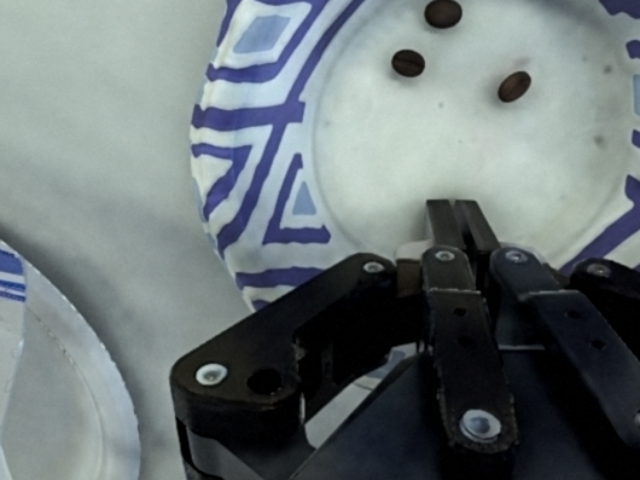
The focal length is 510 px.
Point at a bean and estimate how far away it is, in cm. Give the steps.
Position in the image: (437, 18)
Endpoints: (424, 13), (462, 13)
Span in the image = 462 − 424 = 38 px
Real span ≈ 1.1 cm
Depth = focal length × real span / span in the image = 510 × 1.1 / 38 = 14.8 cm
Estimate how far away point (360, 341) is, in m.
0.125
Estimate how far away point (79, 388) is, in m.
0.207
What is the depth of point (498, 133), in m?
0.160
